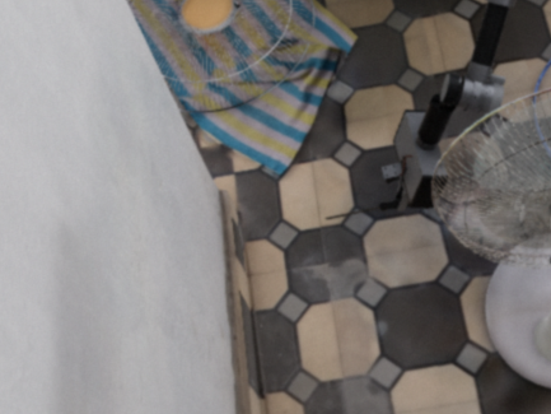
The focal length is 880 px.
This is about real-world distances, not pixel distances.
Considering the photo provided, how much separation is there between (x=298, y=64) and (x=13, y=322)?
1299 mm

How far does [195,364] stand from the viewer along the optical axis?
1.163m

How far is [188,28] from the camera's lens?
1842 millimetres

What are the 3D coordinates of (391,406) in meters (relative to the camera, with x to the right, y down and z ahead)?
(0.198, 0.343, 1.496)

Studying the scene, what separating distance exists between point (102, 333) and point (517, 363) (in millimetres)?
885

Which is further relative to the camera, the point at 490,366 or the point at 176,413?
the point at 490,366

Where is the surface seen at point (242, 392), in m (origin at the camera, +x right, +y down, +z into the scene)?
(-0.054, 0.302, 1.433)

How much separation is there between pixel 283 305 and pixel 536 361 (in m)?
0.460

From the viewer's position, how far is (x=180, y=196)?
1.253 m

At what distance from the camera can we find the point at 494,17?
132.2 cm

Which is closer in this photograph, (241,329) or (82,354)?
(82,354)

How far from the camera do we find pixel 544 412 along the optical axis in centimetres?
144.9

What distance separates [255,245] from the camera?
66.01 inches

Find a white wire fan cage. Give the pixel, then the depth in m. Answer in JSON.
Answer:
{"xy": [200, 12], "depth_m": 1.862}

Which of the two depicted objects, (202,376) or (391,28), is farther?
(391,28)

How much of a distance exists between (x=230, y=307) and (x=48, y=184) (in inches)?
30.98

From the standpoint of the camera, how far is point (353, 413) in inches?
59.15

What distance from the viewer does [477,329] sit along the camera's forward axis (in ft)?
5.026
